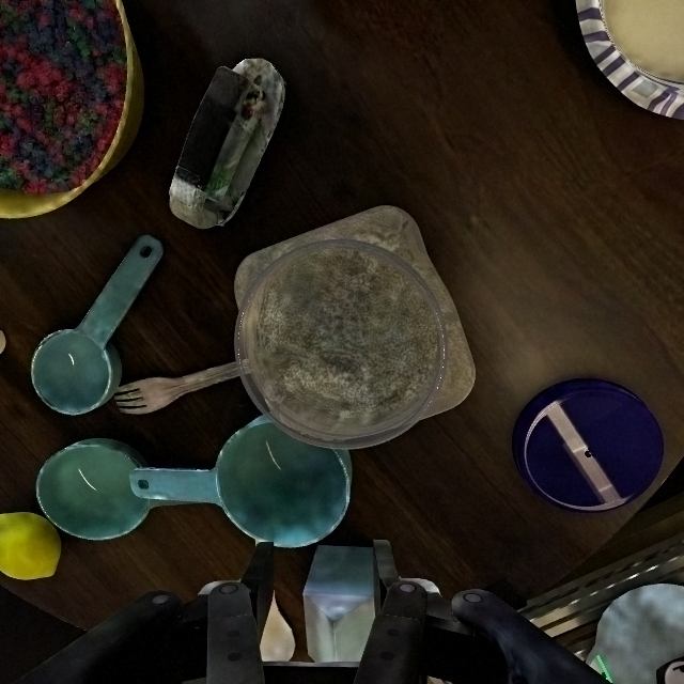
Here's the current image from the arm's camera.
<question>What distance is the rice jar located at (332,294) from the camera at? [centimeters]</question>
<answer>22.6 cm from the camera.</answer>
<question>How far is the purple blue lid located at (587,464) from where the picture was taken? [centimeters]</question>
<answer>Close to 32.9 cm.</answer>
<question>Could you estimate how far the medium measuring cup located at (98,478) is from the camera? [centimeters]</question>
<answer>The medium measuring cup located at (98,478) sits about 40.0 cm away.</answer>
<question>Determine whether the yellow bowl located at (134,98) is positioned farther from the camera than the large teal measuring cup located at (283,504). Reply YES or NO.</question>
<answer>NO</answer>
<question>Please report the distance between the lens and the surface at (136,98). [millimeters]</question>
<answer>That's 294 mm.</answer>
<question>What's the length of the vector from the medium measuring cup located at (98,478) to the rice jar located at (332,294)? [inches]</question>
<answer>I get 11.5 in.</answer>
